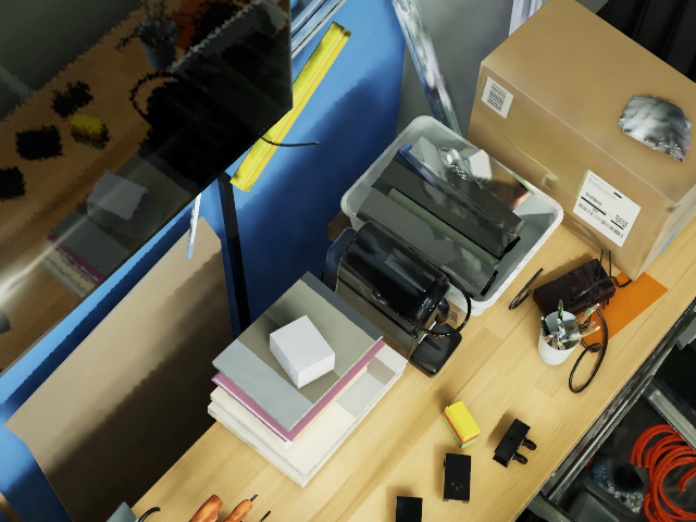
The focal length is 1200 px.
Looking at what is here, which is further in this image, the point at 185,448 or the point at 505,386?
the point at 185,448

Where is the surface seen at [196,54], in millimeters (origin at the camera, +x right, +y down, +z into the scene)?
(-198, -269, 1565)

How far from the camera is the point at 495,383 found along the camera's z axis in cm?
217.9

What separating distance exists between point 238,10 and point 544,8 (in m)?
0.802

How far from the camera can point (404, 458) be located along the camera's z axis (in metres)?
2.107

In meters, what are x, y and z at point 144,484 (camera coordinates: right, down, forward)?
(-0.488, 0.534, 2.869)

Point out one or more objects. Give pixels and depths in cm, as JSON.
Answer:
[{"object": "white pen cup", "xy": [544, 350], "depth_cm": 216.0}, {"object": "black machine", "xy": [408, 295], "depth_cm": 202.0}, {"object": "magenta book", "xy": [227, 387], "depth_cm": 201.1}, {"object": "small white box", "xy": [308, 365], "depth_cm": 194.0}, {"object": "white book", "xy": [315, 443], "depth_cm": 205.3}]

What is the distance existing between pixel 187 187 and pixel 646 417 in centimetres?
179.5

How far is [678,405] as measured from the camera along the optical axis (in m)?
3.179

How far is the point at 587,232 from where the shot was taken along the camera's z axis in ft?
7.489

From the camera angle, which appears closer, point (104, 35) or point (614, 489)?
point (104, 35)

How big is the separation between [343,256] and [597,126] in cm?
49.4

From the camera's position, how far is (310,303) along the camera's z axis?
206.4cm

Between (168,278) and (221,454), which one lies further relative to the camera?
(168,278)

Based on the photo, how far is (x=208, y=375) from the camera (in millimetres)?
2762

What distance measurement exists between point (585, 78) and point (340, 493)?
84.4cm

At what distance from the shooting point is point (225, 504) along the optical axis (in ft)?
6.757

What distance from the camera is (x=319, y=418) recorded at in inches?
81.72
